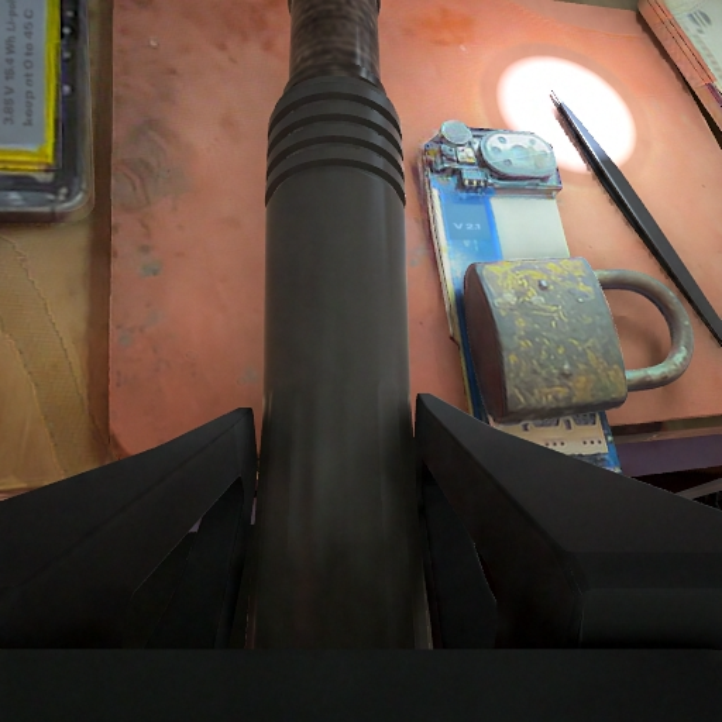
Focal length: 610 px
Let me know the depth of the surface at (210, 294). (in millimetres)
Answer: 180 millimetres
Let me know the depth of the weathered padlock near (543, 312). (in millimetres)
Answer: 178 millimetres
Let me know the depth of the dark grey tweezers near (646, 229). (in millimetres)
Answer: 225 millimetres
